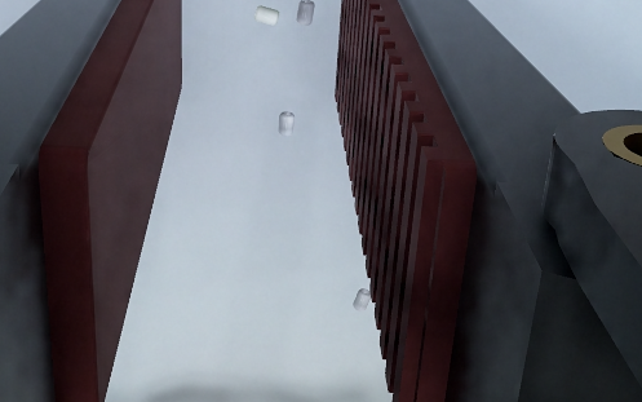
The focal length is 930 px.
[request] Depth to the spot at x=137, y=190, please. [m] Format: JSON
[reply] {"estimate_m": 0.082}
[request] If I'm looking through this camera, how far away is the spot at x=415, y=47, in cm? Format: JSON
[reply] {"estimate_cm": 7.9}
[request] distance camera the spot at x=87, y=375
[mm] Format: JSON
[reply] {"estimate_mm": 64}
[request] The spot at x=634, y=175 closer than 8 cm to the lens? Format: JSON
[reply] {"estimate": true}
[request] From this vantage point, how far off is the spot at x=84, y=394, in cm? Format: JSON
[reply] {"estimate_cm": 6.4}
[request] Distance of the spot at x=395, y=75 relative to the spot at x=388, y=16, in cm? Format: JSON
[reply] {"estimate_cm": 1.6}
